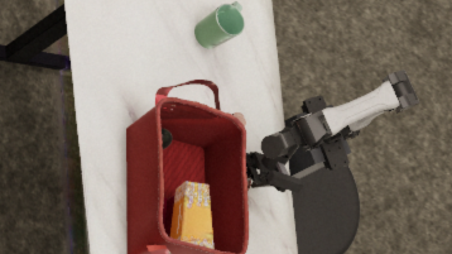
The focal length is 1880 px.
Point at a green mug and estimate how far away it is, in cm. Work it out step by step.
Pixel: (231, 17)
Edges: (195, 38), (241, 14)
Size in pixels = √((241 - 195)² + (38 - 14)²) = 52 px
Actual size ≈ 13.1 cm
Depth = focal length · actual size / size in pixels = 1880 · 13.1 / 52 = 473.6 cm
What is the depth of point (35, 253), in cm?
526.2
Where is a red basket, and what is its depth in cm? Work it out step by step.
Pixel: (202, 156)
Edges: (126, 182), (247, 182)
Size in pixels = 247 - 126 = 121 px
Actual size ≈ 29.3 cm
Depth = focal length · actual size / size in pixels = 1880 · 29.3 / 121 = 455.2 cm
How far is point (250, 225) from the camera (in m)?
4.758
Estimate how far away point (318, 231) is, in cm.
557.3
